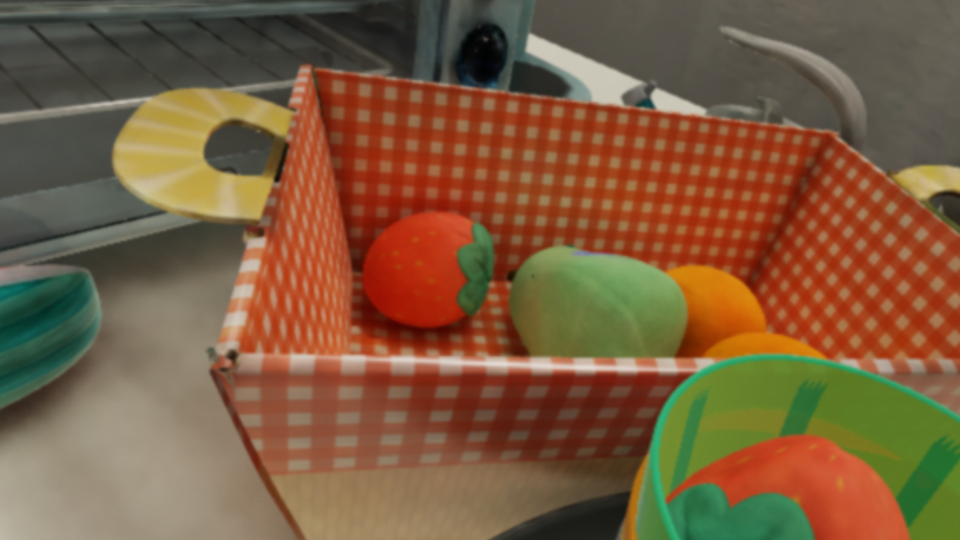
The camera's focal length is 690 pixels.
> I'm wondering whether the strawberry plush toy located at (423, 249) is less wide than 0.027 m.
no
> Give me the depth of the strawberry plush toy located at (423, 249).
0.28 m
